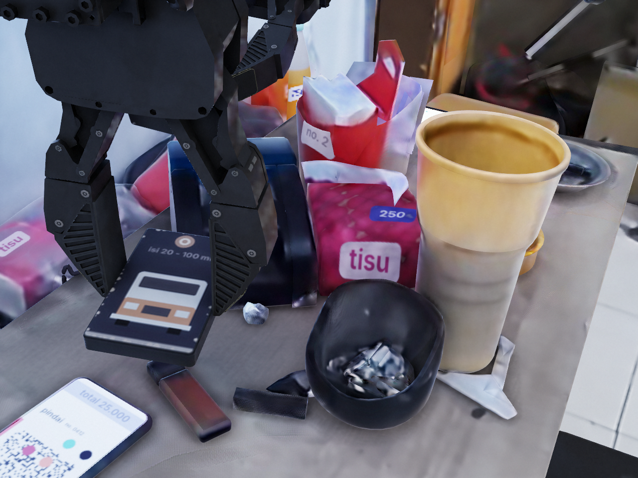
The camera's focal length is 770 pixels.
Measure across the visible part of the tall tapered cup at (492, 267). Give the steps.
True size ~ 18.0 cm
Endpoints: (492, 359), (493, 112)
Apparent size = sqrt((493 - 492)**2 + (359 - 112)**2) = 247 px
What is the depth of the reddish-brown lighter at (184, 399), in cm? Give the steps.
True size ~ 2.3 cm
Endpoints: (174, 407), (202, 386)
Apparent size = sqrt((202 - 174)**2 + (407 - 386)**2) = 35 px
Distance from the camera = focal length * true size / apparent size = 770 * 2.3 / 35 = 50.6 cm
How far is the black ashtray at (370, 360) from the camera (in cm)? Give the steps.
True size ~ 10.4 cm
Endpoints: (347, 423), (400, 283)
Apparent size = sqrt((400 - 347)**2 + (423 - 283)**2) = 150 px
Distance from the camera = focal length * true size / apparent size = 770 * 10.4 / 150 = 53.4 cm
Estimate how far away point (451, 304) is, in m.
0.528
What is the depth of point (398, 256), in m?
0.629
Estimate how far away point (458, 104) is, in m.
1.780
